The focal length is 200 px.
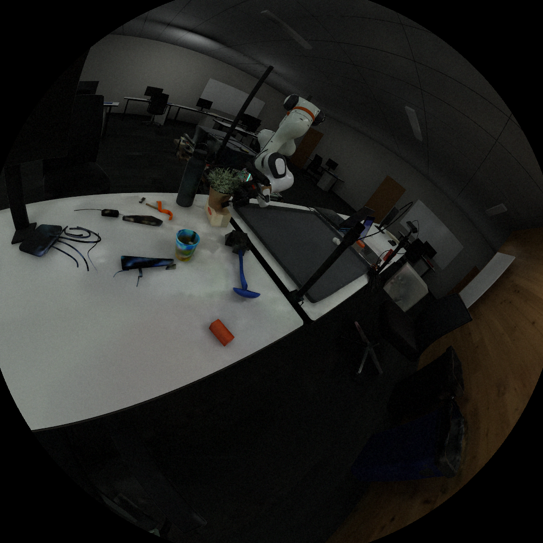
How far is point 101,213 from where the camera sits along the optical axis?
0.482m

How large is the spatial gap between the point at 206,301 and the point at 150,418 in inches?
32.13

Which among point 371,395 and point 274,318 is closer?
point 274,318

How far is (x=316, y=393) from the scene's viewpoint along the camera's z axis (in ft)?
4.109

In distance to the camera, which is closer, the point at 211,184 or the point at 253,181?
the point at 211,184

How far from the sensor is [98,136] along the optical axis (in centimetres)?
80.8

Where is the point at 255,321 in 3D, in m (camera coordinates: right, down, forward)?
(-0.044, 0.139, 0.545)

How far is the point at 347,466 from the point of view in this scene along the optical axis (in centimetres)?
85.8

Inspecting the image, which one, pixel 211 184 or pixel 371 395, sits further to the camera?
pixel 371 395

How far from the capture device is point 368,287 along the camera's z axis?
3.555 feet

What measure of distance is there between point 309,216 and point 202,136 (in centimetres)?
117.2

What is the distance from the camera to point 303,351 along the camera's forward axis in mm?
1482

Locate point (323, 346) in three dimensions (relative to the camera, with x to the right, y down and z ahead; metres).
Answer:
(0.454, 0.659, 1.621)

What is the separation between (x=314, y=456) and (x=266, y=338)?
3.673 ft

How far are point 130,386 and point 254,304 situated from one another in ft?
1.333

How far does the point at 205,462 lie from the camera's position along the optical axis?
2.101 feet

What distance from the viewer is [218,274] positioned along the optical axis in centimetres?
59.6

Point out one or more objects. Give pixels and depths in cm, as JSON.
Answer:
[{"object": "cup", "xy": [183, 245], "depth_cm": 50.7}, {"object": "potted plant", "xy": [217, 193], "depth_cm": 64.5}, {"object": "black flask", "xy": [183, 200], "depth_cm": 72.1}]
